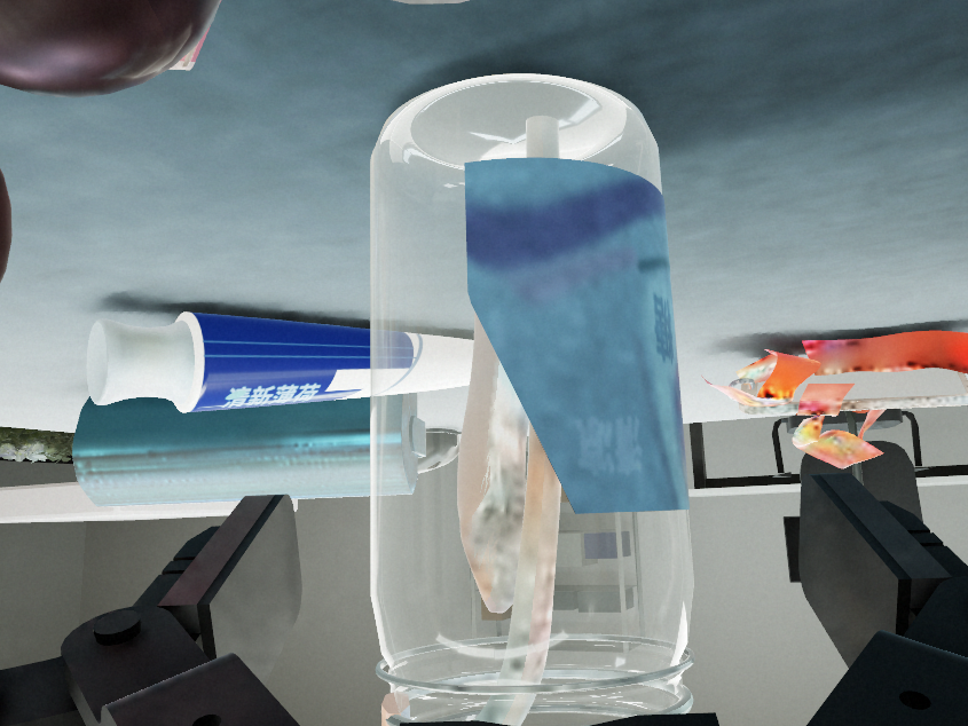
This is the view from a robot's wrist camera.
Relative to the hand, does the orange lanyard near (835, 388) fall on the left or right? Answer in a sentence.
The answer is right.

What's the move from fingertips to point (209, 125), per gripper axis? Reply in plain English.
To get to point (209, 125): 6.6 cm left, 6.8 cm up and 3.1 cm forward.

how far do I still have to push forward to be even with the orange lanyard
Answer in a sentence.
The orange lanyard is 23.4 cm ahead.

